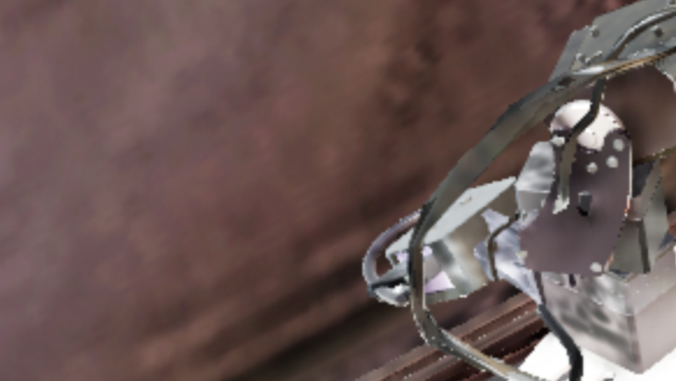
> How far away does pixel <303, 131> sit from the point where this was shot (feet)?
4.9 feet from the camera.
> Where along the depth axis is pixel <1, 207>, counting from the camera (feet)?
It's about 4.7 feet away.
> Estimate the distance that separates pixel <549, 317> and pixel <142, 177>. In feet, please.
~0.7 feet
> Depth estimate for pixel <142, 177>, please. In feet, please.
Close to 4.8 feet.
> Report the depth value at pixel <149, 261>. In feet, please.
Depth: 4.9 feet.
